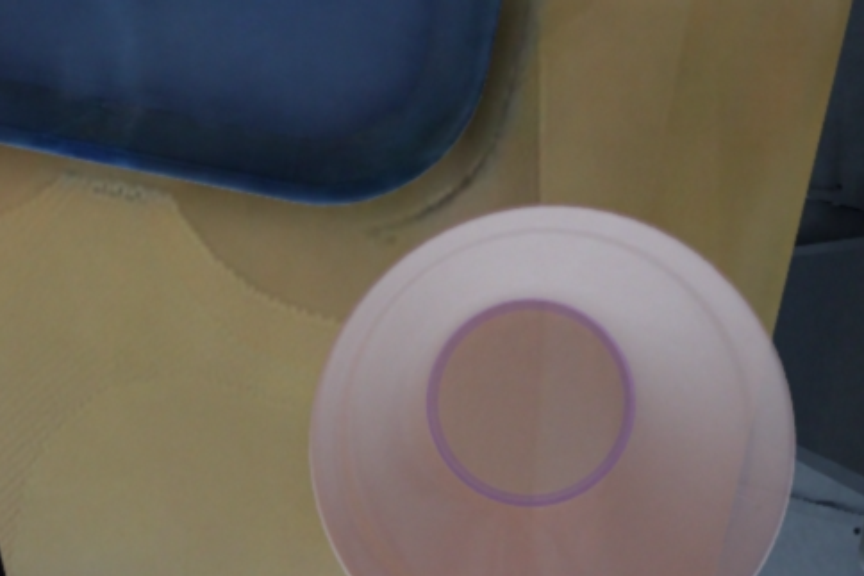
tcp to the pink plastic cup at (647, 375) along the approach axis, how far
4.5 inches.

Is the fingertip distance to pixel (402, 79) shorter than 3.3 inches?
No.

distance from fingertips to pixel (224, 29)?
6.5 inches.

